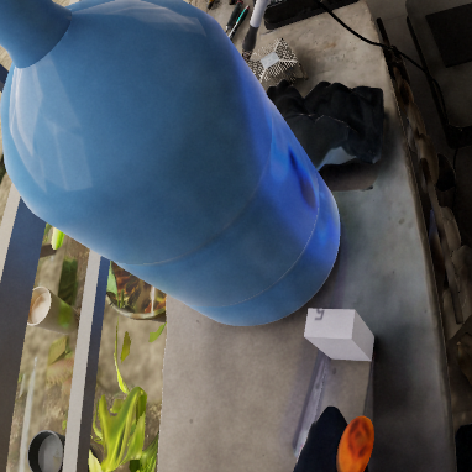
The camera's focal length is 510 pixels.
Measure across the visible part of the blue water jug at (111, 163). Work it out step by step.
Real span ≈ 22.0 cm
Edge pixels: (36, 214), (251, 71)
Span in pixels = √((251 - 36)² + (214 - 71)²) = 258 px
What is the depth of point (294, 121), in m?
0.714
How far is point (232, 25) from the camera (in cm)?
98.4
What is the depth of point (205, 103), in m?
0.379
